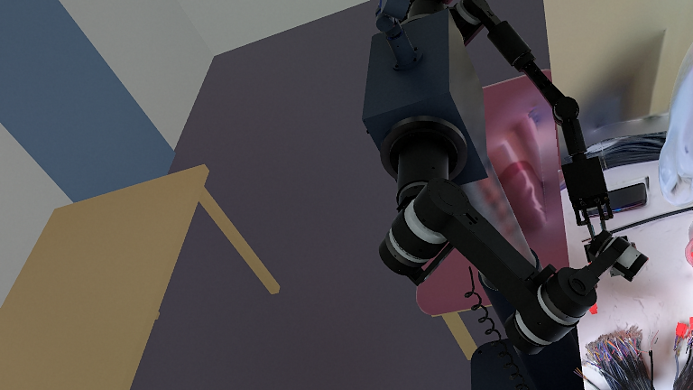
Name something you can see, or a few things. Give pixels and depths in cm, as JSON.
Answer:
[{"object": "black smartphone", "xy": [625, 200], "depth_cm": 212.5}]

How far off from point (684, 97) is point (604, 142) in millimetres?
247

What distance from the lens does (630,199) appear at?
83.48 inches

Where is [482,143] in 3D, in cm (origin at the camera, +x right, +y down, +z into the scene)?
(27.9, -10.5, 164.9)

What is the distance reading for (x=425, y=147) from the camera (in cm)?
148.4

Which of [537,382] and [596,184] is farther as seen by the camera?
[537,382]

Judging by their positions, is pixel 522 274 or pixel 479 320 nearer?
pixel 522 274

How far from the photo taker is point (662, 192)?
2058 mm

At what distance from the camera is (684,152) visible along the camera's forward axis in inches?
81.82

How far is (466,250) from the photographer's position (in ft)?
4.323

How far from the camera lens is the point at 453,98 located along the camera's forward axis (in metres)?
1.500

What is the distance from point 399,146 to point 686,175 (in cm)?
94.3

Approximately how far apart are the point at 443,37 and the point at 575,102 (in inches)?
21.94

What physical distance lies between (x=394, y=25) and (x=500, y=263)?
53.7 cm

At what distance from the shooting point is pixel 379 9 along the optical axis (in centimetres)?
154.4

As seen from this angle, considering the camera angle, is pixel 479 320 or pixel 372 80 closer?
pixel 372 80

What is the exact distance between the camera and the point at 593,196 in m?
1.988

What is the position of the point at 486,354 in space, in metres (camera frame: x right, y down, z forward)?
(0.449, 0.510, 2.573)
